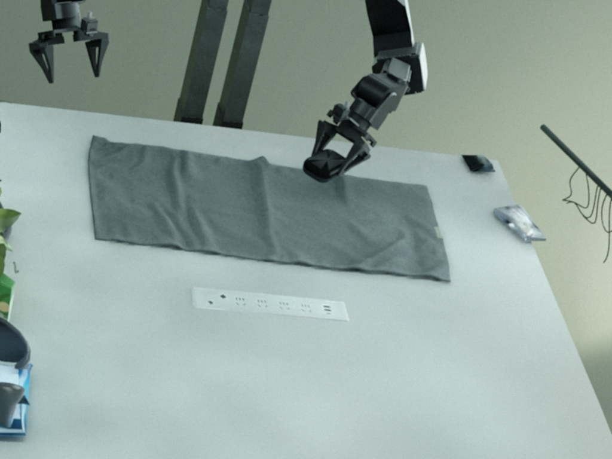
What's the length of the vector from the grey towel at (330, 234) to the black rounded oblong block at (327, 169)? Straight line: 0.13m.
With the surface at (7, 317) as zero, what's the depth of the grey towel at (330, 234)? Approximately 0.50m.
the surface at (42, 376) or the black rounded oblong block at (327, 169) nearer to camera the surface at (42, 376)
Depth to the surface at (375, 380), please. The camera is 3.17m from the surface at (375, 380).
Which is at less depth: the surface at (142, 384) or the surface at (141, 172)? The surface at (142, 384).
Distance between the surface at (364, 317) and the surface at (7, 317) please roughly 0.69m
